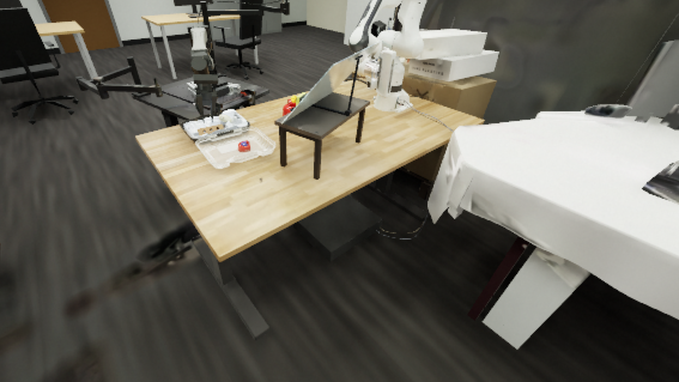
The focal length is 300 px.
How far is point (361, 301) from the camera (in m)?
1.52
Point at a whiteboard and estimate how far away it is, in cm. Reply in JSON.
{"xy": [361, 55], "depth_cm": 100.4}
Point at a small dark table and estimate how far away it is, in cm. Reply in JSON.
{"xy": [302, 126], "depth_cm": 105.4}
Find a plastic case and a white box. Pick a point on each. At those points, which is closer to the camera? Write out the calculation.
Plastic case: at (220, 145), depth: about 131.4 cm
White box: at (455, 42), depth: about 173.0 cm
Compare the depths: 131.4 < 173.0
Closer: plastic case
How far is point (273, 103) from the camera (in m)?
1.74
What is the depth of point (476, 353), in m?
1.33
